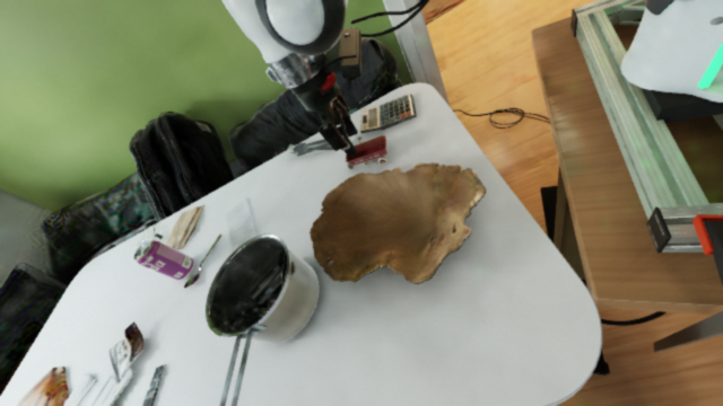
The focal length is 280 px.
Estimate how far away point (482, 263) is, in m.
0.409
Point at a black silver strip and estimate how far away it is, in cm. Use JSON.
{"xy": [154, 389], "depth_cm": 56.1}
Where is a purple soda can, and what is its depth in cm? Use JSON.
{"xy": [179, 264], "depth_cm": 72.1}
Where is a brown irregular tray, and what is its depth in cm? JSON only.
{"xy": [369, 235], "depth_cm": 52.2}
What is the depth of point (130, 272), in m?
0.915
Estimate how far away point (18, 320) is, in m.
1.292
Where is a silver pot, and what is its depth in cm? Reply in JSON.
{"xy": [288, 311], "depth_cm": 44.1}
